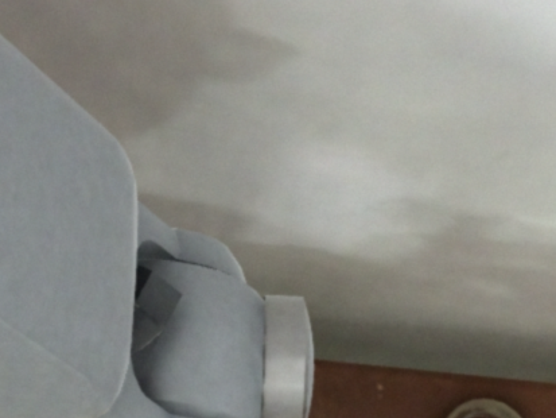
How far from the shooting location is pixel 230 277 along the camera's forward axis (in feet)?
2.35

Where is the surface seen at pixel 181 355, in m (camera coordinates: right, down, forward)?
(-0.034, 0.052, 0.686)

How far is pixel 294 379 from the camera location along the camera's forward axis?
704 mm

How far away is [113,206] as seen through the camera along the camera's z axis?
63.6cm

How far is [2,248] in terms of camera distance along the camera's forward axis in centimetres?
56.9

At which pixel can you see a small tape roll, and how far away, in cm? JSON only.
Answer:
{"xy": [496, 407], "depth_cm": 105.5}

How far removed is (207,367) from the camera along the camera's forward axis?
0.69 metres

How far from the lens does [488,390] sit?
1.07m

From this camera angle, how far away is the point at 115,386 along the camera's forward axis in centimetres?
62.8

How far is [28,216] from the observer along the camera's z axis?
23.04 inches
